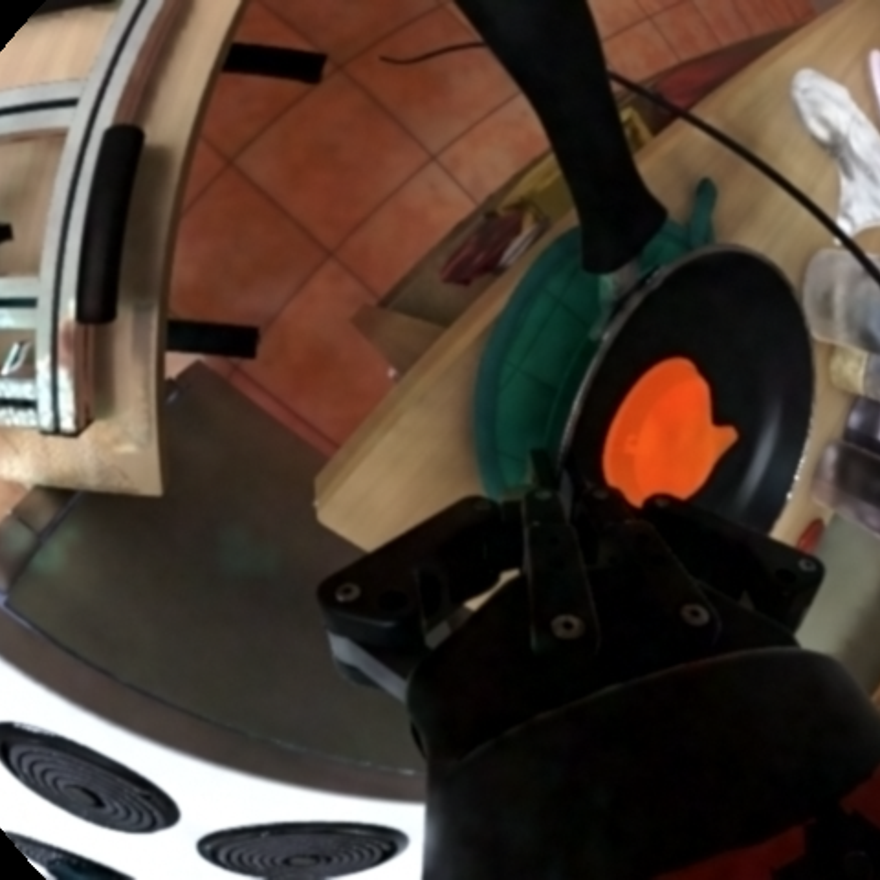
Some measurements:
Input: I need the offset from my fingertips to the white cloth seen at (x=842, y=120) along my own left/right, up/down and forward/back axes. In inches, please.
Output: 10.5in right, then 9.7in up, then 4.3in forward
Input: Could you tell me how far to the left or right the orange blob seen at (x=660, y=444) is from the fingers, in inches?
Output: 2.4in right
Input: Checking alignment with the tall container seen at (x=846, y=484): does the arm go left or right?
Output: Right
